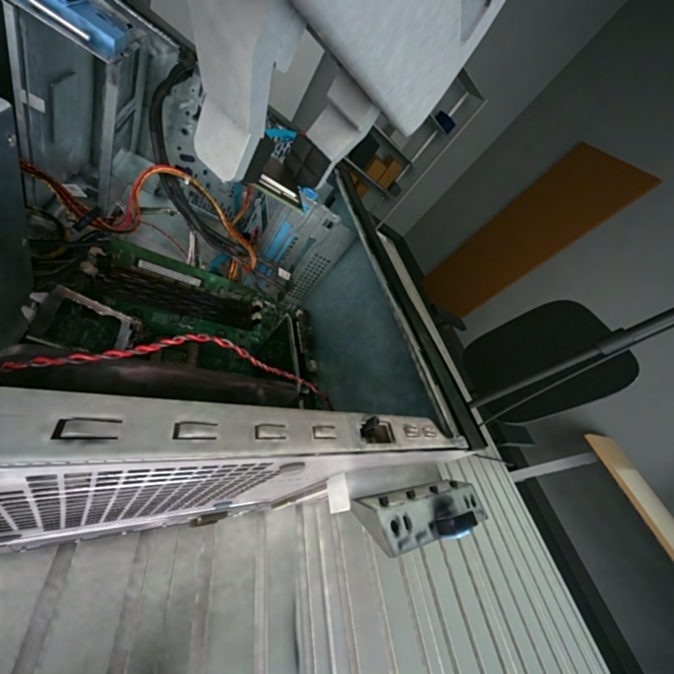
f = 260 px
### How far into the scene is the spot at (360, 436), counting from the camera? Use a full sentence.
Along the camera's viewing axis, the spot at (360, 436) is 10.7 cm out.

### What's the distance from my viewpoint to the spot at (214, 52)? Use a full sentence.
The range from the camera to the spot at (214, 52) is 6.5 cm.

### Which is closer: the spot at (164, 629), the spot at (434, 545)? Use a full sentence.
Between the spot at (164, 629) and the spot at (434, 545), the one closer to the camera is the spot at (164, 629).

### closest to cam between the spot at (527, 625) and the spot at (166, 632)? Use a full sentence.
Looking at the spot at (527, 625) and the spot at (166, 632), the camera sits closer to the spot at (166, 632).

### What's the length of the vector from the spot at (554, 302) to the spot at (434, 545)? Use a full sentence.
Measured point to point, the spot at (554, 302) and the spot at (434, 545) are 131.2 cm apart.

